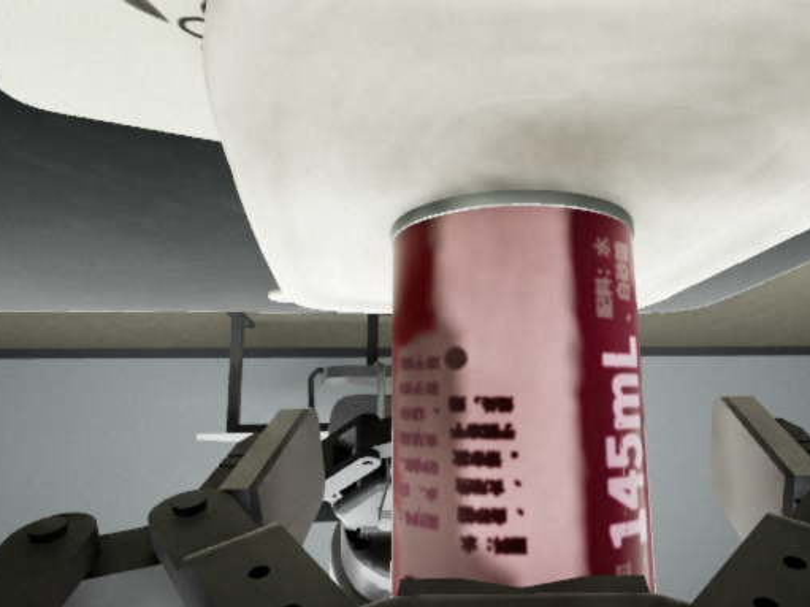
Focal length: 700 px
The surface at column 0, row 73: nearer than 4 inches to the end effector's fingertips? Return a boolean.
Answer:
False
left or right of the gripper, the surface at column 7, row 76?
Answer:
Left.
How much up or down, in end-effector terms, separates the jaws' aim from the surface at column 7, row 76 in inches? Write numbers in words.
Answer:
Up three inches.
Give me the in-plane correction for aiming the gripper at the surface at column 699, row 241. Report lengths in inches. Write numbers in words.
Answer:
Right two inches, up two inches.
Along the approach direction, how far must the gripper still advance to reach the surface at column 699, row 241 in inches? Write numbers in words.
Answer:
One inch.
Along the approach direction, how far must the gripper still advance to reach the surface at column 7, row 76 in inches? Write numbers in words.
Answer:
Two inches.
